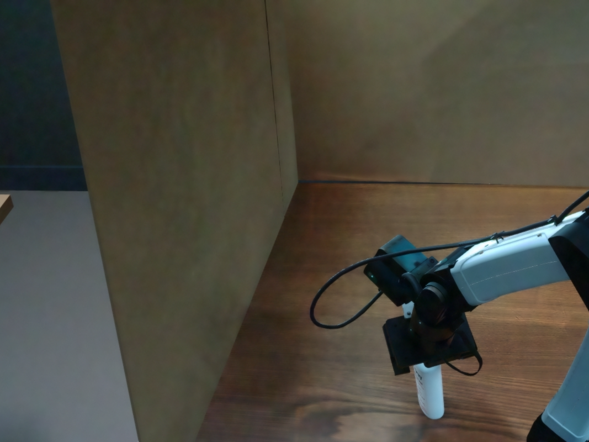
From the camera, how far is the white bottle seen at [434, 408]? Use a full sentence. The depth of the white bottle seen at [434, 408] is 5.0 feet.
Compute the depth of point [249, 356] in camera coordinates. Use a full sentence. In camera coordinates, point [249, 356] has a depth of 5.6 feet.
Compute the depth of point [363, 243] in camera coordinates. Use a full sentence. The distance from the camera to point [363, 243] comes out to 6.3 feet.
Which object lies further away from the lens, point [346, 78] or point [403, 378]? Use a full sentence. Of point [346, 78] and point [403, 378], the one with the larger depth is point [346, 78].
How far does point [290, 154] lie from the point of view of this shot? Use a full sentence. From the lens, point [290, 154] is about 6.7 feet away.
